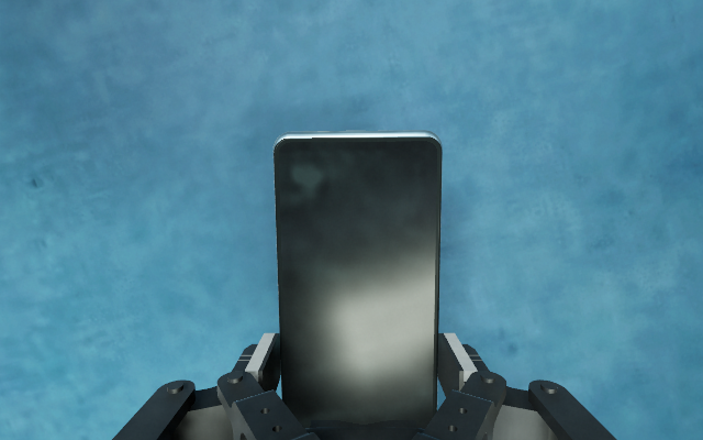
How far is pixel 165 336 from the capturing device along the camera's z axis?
0.813 ft

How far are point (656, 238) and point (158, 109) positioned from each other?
1.000 feet

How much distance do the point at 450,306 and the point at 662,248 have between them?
0.433 ft

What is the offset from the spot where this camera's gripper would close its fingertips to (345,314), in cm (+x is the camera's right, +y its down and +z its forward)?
(-0.6, -1.9, -0.8)

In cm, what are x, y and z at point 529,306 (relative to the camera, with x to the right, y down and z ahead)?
(11.0, 5.3, 24.5)

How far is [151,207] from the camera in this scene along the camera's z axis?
237mm

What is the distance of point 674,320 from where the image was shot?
9.67 inches

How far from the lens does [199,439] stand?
12.9 centimetres

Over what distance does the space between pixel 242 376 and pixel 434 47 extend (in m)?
0.195

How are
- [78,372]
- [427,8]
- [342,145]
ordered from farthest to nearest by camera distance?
[78,372]
[427,8]
[342,145]

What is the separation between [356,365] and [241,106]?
156mm

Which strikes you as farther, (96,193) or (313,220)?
(96,193)

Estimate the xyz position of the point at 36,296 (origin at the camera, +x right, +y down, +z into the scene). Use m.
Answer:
(-0.194, 0.047, 0.245)

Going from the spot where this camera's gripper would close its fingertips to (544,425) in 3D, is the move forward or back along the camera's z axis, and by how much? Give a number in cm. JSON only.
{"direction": "back", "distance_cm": 5.7}

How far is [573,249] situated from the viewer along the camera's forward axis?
0.240 meters

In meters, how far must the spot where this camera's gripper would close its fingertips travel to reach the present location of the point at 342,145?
0.094

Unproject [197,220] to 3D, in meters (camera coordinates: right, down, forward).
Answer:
(-0.093, 0.000, 0.238)

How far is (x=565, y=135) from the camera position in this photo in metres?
0.231

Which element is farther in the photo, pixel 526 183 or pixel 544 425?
pixel 526 183

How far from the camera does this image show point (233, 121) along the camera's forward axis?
0.231m

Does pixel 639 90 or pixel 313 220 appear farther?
pixel 639 90

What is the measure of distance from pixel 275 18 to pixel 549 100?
6.45 inches

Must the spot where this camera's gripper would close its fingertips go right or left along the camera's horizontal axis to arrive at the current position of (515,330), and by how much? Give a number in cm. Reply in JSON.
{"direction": "right", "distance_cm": 9.9}

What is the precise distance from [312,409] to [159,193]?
151mm

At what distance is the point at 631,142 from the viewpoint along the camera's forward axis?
23.2 cm

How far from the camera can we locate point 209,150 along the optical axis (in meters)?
0.233

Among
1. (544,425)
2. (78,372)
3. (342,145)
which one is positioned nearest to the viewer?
(544,425)
